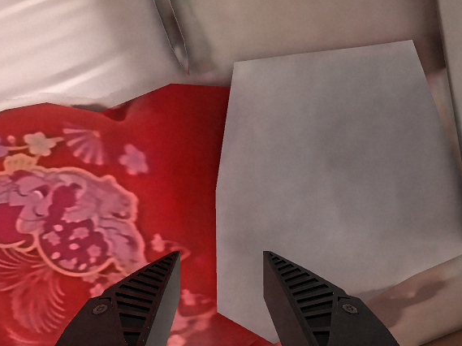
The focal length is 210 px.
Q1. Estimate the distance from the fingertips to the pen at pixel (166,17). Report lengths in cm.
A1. roughly 17.1 cm

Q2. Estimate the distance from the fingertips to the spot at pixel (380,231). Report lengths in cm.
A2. roughly 14.3 cm

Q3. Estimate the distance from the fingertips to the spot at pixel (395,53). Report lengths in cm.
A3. roughly 21.0 cm

